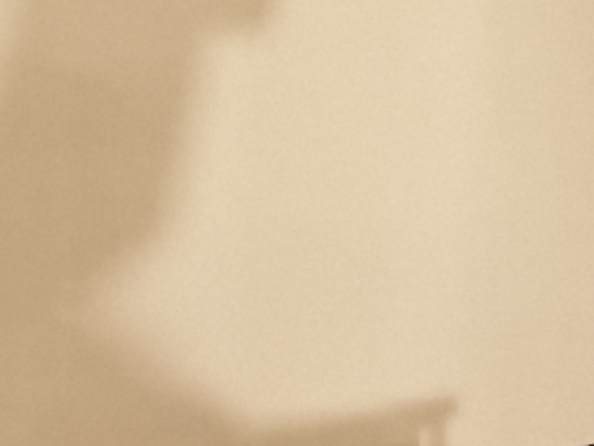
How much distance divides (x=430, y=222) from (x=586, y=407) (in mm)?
78

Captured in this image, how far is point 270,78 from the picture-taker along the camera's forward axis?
0.322ft

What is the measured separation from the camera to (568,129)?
4.35 inches

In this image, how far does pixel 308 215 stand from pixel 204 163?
26 mm

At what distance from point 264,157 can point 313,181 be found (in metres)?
0.01

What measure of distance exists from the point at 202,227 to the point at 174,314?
0.02 meters

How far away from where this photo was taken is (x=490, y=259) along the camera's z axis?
10.7cm

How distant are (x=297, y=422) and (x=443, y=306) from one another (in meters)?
0.05

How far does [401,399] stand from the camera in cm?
10.4

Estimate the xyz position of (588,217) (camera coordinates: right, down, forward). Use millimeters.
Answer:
(93, -2, 112)

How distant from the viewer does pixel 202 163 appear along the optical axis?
0.10 meters

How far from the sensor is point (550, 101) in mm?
110

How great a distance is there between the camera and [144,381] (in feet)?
0.31

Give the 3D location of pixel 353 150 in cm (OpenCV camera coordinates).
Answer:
(1.6, -1.9, 10.1)

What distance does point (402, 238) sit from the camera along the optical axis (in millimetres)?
103

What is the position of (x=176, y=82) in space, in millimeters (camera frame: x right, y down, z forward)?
(-25, -32, 95)

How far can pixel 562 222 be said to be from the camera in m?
0.11

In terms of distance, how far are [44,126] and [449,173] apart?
9.3cm
